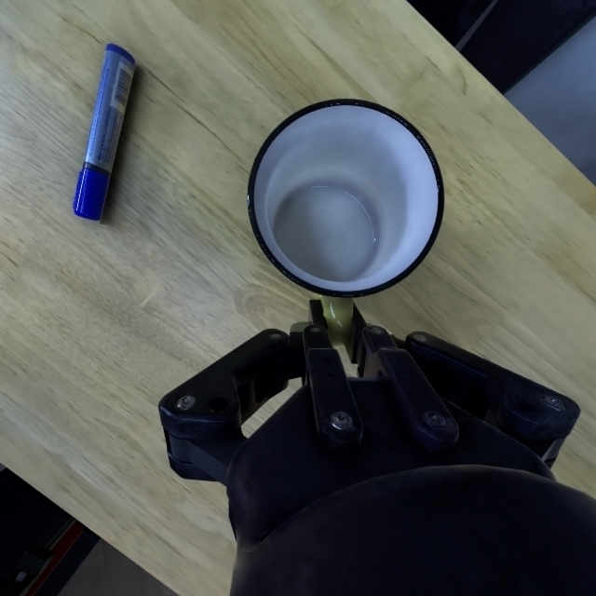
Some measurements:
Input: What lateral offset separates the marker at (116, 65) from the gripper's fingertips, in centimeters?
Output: Approximately 14.8 cm left.
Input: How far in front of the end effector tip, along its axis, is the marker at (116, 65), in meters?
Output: 0.096 m ahead.
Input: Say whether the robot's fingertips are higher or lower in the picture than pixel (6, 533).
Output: The robot's fingertips are higher in the picture.
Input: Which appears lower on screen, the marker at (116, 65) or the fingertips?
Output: The fingertips are lower in the shot.
